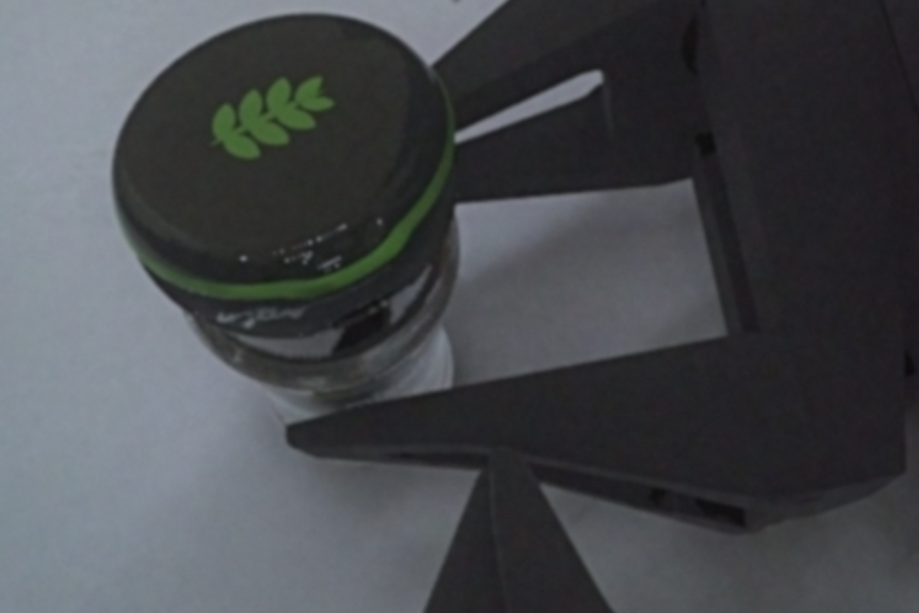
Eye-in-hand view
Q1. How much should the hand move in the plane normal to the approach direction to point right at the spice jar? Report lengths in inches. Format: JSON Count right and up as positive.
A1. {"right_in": -0.7, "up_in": 1.2}

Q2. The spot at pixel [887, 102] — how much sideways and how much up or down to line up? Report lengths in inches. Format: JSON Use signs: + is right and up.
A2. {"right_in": 2.0, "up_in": 1.3}

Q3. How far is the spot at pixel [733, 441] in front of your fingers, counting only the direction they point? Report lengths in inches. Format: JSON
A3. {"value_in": 0.4}

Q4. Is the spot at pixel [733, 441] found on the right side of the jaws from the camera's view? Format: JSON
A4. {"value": true}

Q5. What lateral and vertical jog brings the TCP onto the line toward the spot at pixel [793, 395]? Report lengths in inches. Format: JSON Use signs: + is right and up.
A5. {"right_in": 1.4, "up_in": 0.3}

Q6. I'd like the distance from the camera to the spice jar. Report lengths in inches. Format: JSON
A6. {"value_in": 4.0}

